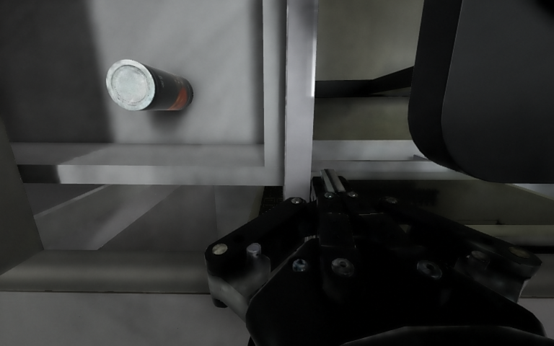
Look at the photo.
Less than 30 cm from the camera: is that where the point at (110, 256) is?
yes
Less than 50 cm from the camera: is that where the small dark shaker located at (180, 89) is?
yes
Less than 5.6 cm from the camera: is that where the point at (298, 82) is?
no
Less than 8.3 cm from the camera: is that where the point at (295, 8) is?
no
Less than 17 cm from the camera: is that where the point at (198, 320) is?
yes
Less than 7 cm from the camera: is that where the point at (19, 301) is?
no
